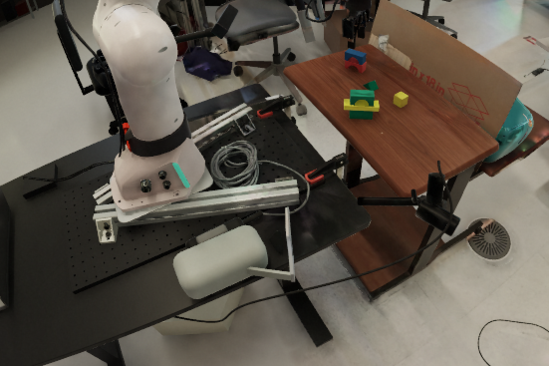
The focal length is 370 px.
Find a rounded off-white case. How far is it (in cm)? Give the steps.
Pixel: (240, 259)
Edges: (173, 265), (291, 244)
Size in the image = √((291 - 173)² + (265 - 244)²) = 120 px
True size ≈ 21.8 cm
Distance from the camera = focal length · true size / size in the image = 370 · 21.8 / 120 = 67.2 cm
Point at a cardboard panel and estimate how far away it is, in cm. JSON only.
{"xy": [497, 92], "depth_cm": 84.6}
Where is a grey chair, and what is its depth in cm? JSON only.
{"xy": [270, 19], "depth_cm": 178.3}
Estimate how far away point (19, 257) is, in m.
0.704
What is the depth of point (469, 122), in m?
0.918
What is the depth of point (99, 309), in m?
0.627
